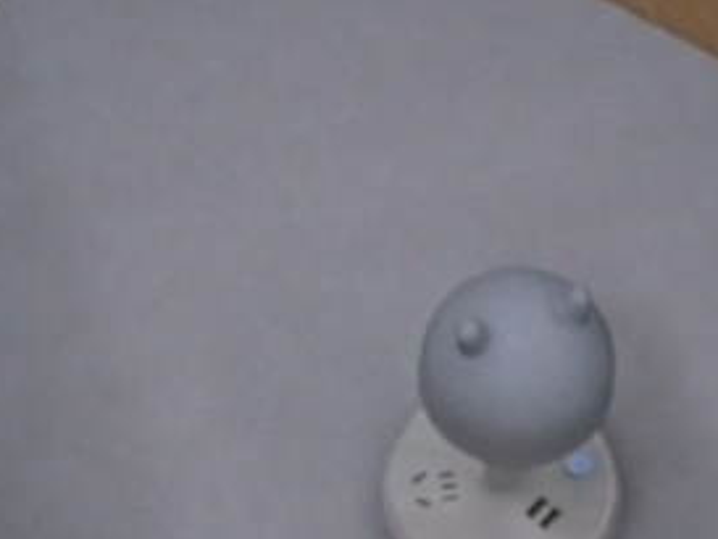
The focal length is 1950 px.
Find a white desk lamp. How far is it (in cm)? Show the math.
Location: (493, 519)
Edge pixels: (399, 435), (602, 435)
Apparent span = 602 - 399 = 203 px
Real span ≈ 10.3 cm
Depth = focal length × real span / apparent span = 1950 × 10.3 / 203 = 98.9 cm
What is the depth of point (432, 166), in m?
1.094
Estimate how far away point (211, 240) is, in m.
1.071
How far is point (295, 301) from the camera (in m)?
1.055
